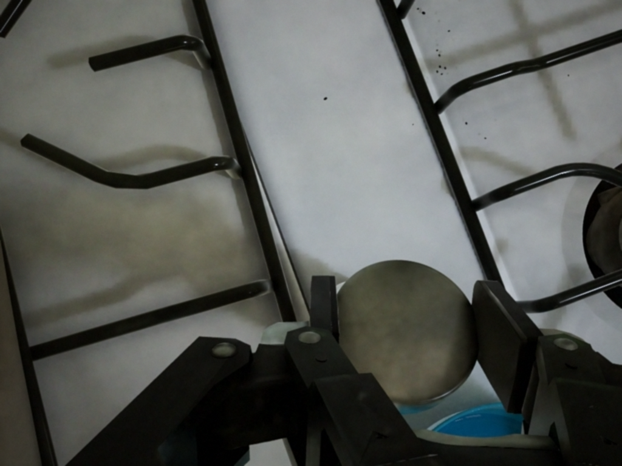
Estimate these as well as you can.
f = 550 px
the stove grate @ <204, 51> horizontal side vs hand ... Left
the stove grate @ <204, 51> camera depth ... 256 millimeters
